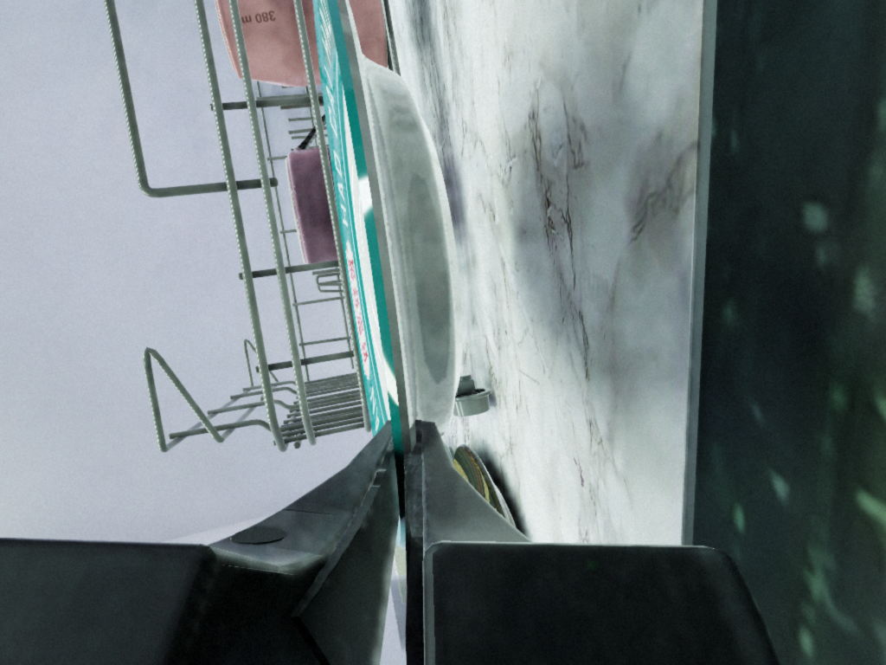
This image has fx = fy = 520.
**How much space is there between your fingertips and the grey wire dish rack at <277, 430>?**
Close to 0.225 meters.

